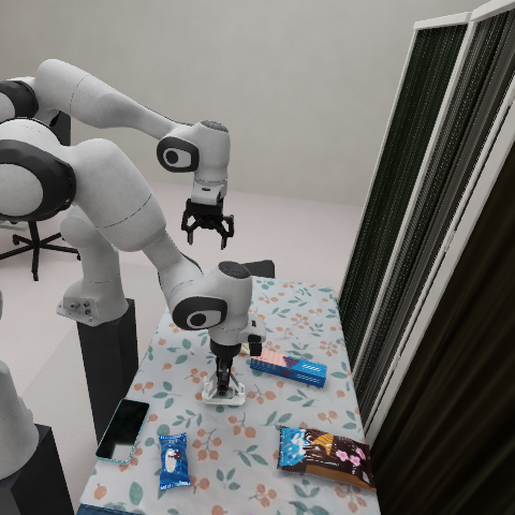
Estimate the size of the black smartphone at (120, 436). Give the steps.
True span ≈ 15.1 cm
Edges: (110, 462), (134, 400)
Span in the image = √((134 - 110)² + (462 - 400)²) = 66 px
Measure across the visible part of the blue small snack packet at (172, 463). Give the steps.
True span ≈ 11.1 cm
Edges: (170, 435), (175, 486)
Span in the image = √((175 - 170)² + (486 - 435)²) = 51 px
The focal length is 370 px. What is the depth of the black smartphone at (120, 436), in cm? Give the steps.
Distance from the camera = focal length · true span / span in the image = 370 · 15.1 / 66 = 84.7 cm
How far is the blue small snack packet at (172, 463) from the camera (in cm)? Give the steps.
Distance from the camera = focal length · true span / span in the image = 370 · 11.1 / 51 = 80.5 cm
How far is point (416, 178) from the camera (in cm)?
124.8
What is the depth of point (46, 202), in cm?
46.6
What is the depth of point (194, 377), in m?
1.004
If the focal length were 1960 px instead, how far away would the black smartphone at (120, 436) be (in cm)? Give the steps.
Distance from the camera = focal length · true span / span in the image = 1960 · 15.1 / 66 = 448.4 cm
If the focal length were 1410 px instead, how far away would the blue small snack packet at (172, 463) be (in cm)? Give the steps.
Distance from the camera = focal length · true span / span in the image = 1410 · 11.1 / 51 = 306.9 cm
